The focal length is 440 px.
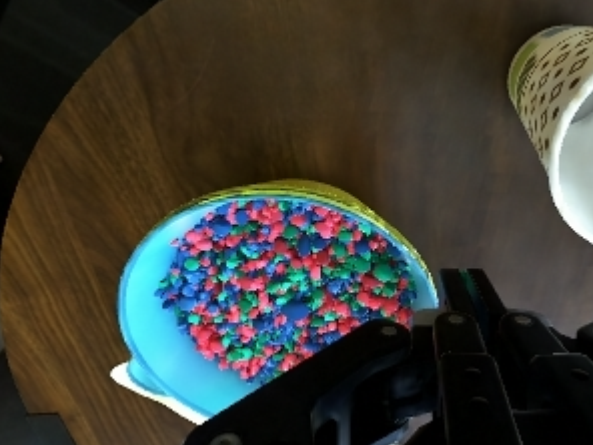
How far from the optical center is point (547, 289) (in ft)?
1.010

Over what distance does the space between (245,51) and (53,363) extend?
306 millimetres

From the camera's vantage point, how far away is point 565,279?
0.986 ft

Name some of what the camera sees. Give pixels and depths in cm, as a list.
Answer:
- bowl (179, 369): 30.8 cm

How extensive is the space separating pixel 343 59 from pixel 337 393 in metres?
0.195

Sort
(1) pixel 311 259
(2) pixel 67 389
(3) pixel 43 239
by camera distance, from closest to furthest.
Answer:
(1) pixel 311 259, (3) pixel 43 239, (2) pixel 67 389

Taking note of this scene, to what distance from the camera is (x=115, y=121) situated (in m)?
0.292

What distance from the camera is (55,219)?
13.40 inches

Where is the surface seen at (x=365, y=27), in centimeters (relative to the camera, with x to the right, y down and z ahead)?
(4.0, -11.1, 23.2)

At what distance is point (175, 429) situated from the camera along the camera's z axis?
44.9 cm

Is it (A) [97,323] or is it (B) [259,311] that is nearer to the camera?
(B) [259,311]

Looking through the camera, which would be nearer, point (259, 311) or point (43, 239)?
point (259, 311)

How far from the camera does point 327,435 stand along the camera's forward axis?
105mm

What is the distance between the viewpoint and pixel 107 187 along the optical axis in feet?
1.048

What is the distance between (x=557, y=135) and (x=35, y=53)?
157.5cm

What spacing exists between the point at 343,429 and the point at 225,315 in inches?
8.03

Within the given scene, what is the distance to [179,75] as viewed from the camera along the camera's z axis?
0.878 ft

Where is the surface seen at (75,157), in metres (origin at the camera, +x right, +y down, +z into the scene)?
(-0.133, -0.046, 0.311)
